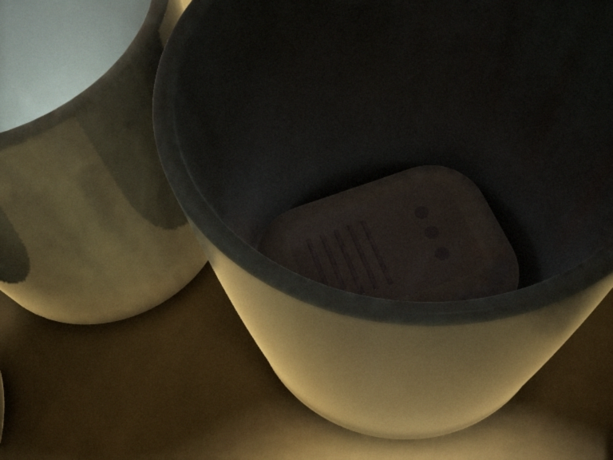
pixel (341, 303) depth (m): 0.104
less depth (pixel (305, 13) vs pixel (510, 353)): pixel (510, 353)
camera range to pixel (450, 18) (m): 0.163
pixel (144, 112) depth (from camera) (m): 0.146
